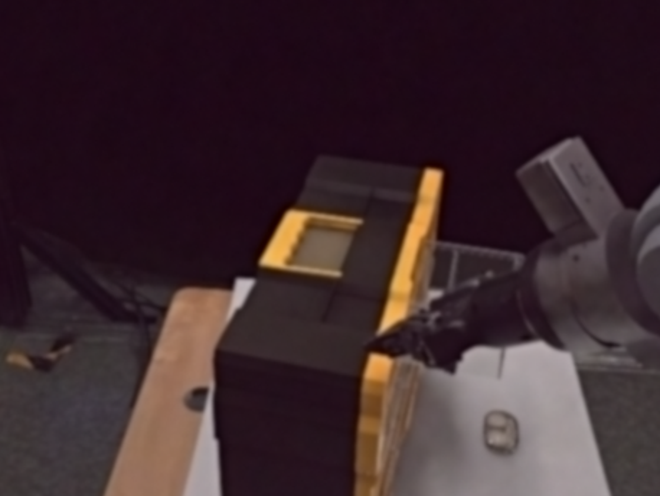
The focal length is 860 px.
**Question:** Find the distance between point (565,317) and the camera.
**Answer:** 51.3 cm

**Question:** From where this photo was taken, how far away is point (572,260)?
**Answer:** 50.1 cm

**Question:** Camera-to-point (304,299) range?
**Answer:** 82.2 cm

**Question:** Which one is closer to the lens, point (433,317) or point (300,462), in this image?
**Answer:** point (433,317)

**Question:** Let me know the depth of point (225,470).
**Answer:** 81.9 cm

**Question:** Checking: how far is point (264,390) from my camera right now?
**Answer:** 75.0 cm

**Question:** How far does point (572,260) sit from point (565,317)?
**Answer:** 3.6 cm

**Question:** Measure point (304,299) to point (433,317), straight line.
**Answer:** 25.3 cm

